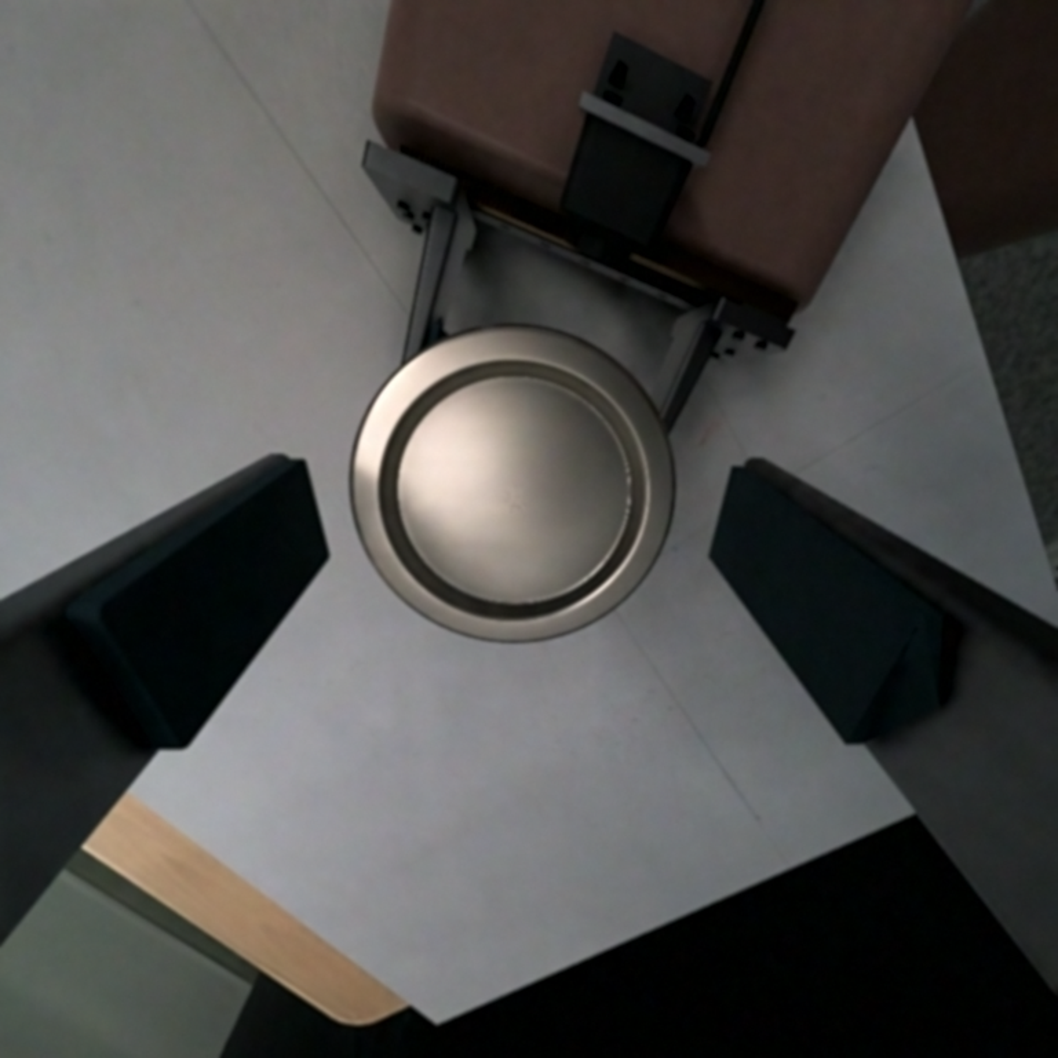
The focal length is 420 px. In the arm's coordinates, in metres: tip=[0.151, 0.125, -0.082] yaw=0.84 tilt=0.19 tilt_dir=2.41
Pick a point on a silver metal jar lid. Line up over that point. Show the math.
Silver metal jar lid: at (513, 543)
Where the gripper would land: (519, 497)
Gap right in the image ≈ -0.001 m
Gap up in the image ≈ -0.011 m
Image right, in the arm's axes = (cos(yaw), sin(yaw)) = (cos(0.84), sin(0.84)) = (0.667, 0.745)
Image up, in the arm's axes = (-sin(yaw), cos(yaw)) = (-0.745, 0.667)
Move = gap right × image right + gap up × image up = -0.001 × (0.667, 0.745) + (-0.011) × (-0.745, 0.667) = (0.008, -0.008) m
Goal = tip + move = (0.151, 0.125) + (0.008, -0.008) = (0.159, 0.117) m
Length of the move = √(0.008² + (-0.008)²) = 0.011 m
Already lined up (within 0.02 m)? 0.011 < 0.02, so yes
